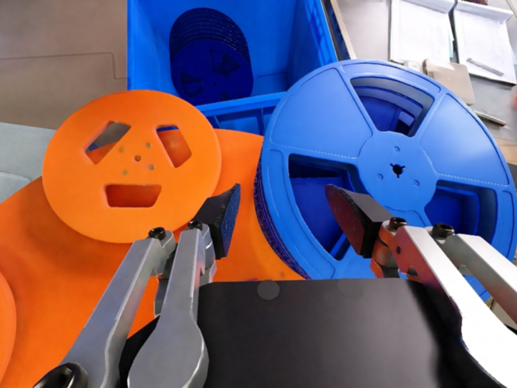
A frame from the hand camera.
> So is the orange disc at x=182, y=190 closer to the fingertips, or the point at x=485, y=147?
the orange disc at x=182, y=190
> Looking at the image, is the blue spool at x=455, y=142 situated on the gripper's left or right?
right
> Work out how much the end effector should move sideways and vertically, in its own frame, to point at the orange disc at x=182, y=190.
left 15 centimeters; down 7 centimeters
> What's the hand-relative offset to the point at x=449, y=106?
right 24 centimeters; up 6 centimeters; forward 16 centimeters
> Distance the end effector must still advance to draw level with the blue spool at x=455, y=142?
~13 centimeters
